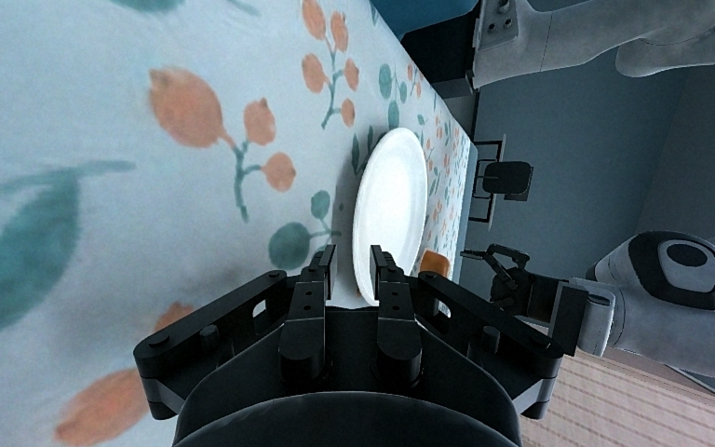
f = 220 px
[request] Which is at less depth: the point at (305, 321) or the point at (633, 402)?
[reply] The point at (305, 321)
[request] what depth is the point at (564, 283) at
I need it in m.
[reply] 0.307 m
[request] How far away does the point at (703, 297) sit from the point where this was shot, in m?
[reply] 0.267 m
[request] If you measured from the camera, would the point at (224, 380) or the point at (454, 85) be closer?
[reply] The point at (224, 380)
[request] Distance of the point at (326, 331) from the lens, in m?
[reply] 0.076 m
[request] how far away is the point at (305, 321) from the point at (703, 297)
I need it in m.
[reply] 0.474 m
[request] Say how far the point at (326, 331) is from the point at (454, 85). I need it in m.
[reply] 0.716 m
